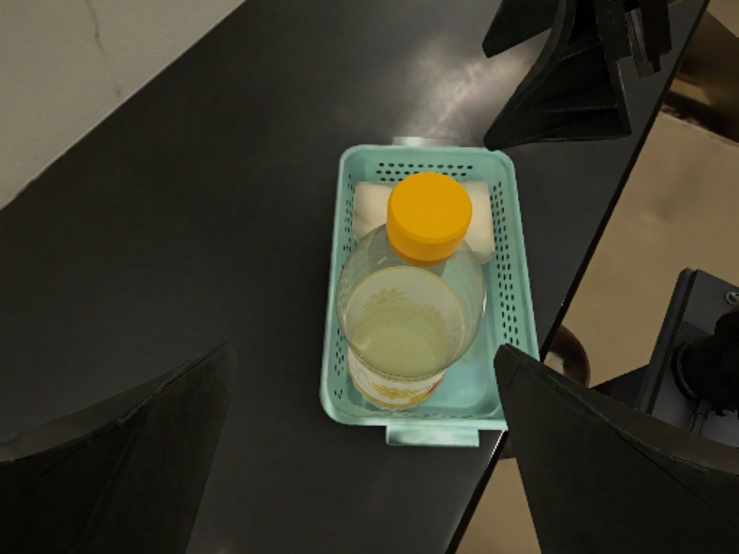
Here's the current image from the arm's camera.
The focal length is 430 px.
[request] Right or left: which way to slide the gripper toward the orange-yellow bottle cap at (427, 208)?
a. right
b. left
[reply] a
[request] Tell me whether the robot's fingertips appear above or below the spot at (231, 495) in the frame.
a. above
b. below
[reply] a
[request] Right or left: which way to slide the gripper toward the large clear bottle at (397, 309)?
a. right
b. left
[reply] a
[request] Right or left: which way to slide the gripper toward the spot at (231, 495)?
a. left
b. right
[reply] a
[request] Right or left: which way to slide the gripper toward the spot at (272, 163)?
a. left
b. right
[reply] a
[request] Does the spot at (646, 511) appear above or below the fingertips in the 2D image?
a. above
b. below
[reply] b
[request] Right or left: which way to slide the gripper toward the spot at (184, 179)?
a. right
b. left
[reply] b
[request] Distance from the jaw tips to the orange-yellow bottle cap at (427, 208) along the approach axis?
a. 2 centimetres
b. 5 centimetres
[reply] b
